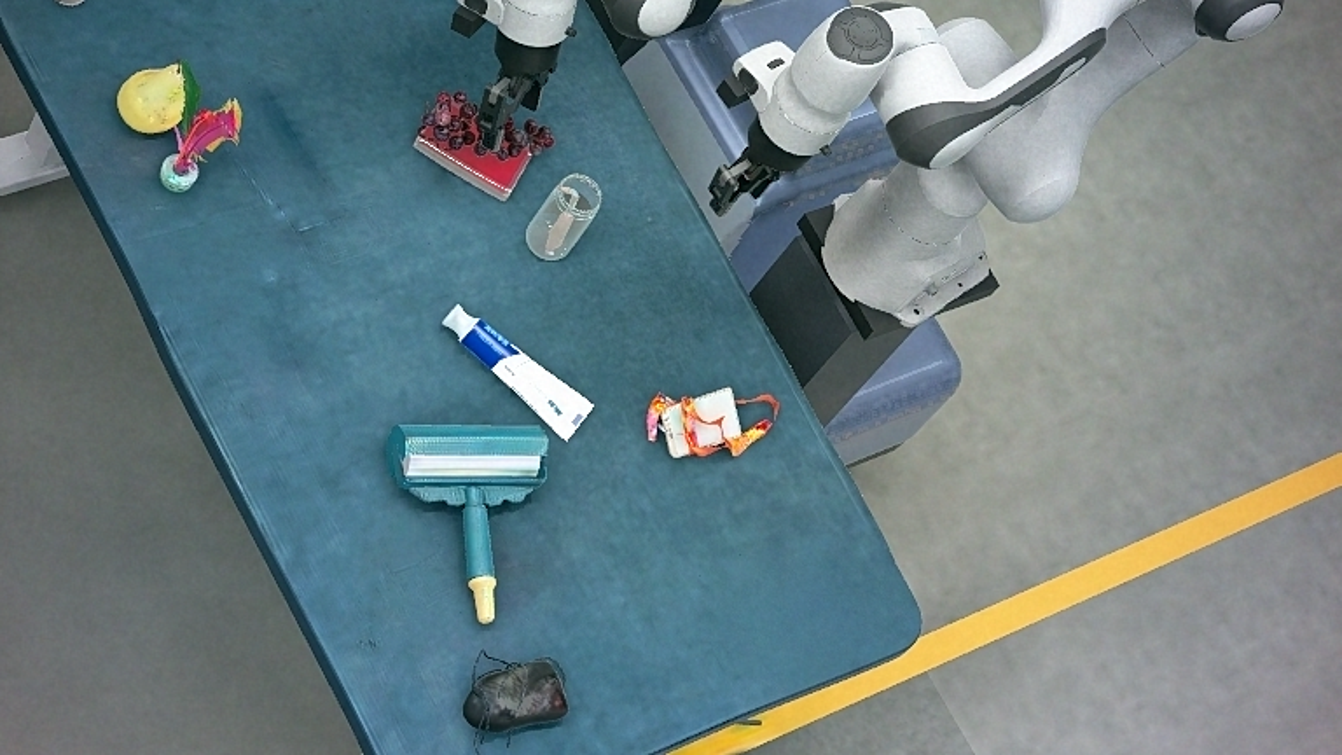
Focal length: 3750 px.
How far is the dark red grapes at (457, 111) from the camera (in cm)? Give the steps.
Actual size ≈ 7.3 cm
Edge pixels: (450, 150), (462, 90)
Size in the image = √((462 − 450)² + (150 − 90)²) = 61 px
Depth = focal length × actual size / size in the image = 3750 × 7.3 / 61 = 448.8 cm
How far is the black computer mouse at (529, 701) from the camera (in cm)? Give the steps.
Actual size ≈ 11.6 cm
Edge pixels: (464, 701), (567, 701)
Size in the image = 567 − 464 = 103 px
Depth = focal length × actual size / size in the image = 3750 × 11.6 / 103 = 422.3 cm
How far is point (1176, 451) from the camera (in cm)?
560.5
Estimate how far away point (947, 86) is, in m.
3.942
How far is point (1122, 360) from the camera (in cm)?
564.7
